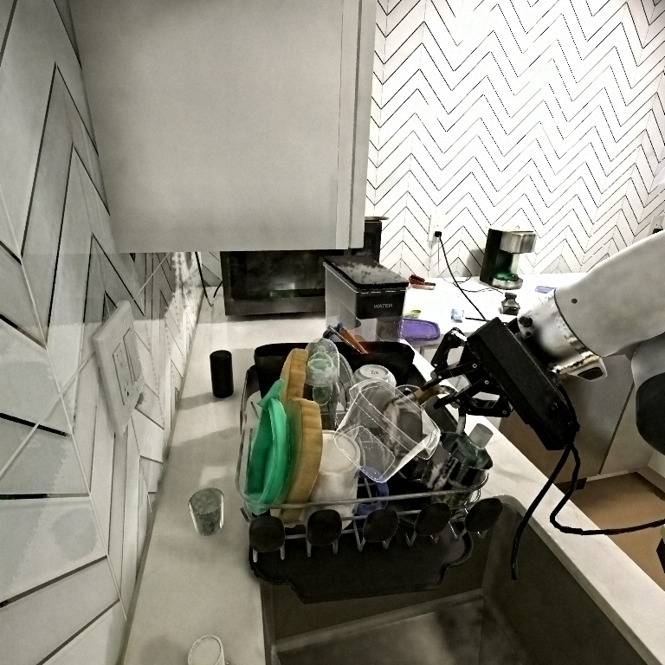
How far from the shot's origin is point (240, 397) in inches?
33.46

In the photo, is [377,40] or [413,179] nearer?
[377,40]

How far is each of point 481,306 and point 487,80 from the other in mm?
968

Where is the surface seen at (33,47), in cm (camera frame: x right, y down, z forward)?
(-23.9, -22.8, 30.3)

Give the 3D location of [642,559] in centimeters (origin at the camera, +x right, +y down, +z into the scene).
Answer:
(125.4, 92.1, 153.4)

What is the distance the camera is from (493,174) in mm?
1769

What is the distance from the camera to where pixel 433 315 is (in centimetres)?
138.9

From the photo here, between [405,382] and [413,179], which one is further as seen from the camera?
[413,179]

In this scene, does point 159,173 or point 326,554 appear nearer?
point 159,173

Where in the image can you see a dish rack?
(262, 536)

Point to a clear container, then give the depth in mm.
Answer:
(370, 432), 410 mm

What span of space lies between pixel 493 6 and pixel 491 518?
1.903 metres

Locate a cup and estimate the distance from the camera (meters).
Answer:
(210, 524), 0.516 meters

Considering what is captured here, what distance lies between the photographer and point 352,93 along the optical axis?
1.536 ft

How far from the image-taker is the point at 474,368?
49.3cm

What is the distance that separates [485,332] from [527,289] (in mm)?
1570

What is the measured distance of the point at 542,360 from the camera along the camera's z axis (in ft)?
1.350

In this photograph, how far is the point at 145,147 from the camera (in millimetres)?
439

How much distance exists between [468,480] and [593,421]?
1.539 metres

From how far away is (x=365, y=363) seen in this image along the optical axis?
2.317 feet
